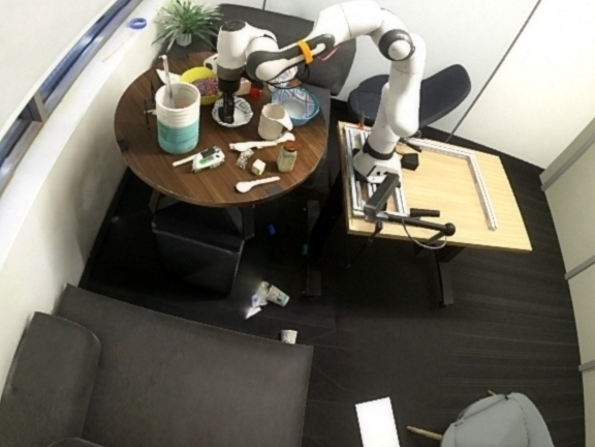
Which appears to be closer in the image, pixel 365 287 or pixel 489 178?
pixel 489 178

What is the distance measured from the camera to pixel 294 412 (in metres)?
1.442

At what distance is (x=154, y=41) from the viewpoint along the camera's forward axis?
77.30 inches

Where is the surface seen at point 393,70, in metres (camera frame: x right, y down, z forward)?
(0.321, -0.497, 1.153)

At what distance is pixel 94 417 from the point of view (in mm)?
1207

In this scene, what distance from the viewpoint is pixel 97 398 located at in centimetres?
124.7

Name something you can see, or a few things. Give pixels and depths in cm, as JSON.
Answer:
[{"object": "pot plant", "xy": [184, 36], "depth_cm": 207.9}, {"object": "gray chair", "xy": [496, 427], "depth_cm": 161.0}]

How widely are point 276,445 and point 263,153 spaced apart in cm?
112.6

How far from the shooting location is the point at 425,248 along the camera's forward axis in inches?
62.18

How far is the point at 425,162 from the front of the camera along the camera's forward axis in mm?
1763

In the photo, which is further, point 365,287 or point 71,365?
point 365,287

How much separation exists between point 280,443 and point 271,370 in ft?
1.027

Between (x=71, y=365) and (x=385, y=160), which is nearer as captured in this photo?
(x=71, y=365)

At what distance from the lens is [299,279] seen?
2152 millimetres

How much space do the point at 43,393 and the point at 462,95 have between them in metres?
2.745

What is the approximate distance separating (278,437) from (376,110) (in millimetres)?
2152

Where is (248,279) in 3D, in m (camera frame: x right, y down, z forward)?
(-0.271, 0.314, 2.079)

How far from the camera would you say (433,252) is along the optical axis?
8.138 feet
